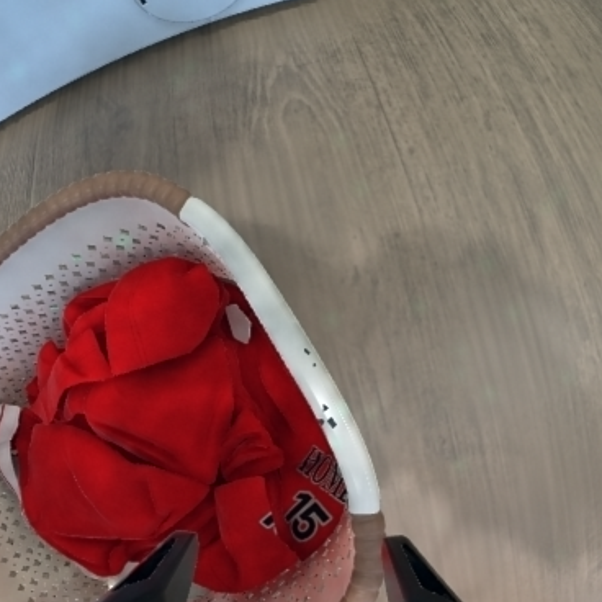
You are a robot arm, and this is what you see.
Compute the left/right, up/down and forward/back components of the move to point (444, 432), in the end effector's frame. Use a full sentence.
Using the gripper's own axes, the move from the fingertips to point (444, 432) is 9.3 cm to the right, 4.7 cm down and 17.2 cm forward.
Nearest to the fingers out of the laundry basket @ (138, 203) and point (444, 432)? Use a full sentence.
If you compare the laundry basket @ (138, 203) and point (444, 432), the one nearest the gripper jaws is the laundry basket @ (138, 203).
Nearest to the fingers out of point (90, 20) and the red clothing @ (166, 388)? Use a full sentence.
If you compare point (90, 20) and the red clothing @ (166, 388), the one nearest the gripper jaws is the red clothing @ (166, 388).
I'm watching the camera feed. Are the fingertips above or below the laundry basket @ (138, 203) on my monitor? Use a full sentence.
The fingertips appear below the laundry basket @ (138, 203) in the shot.
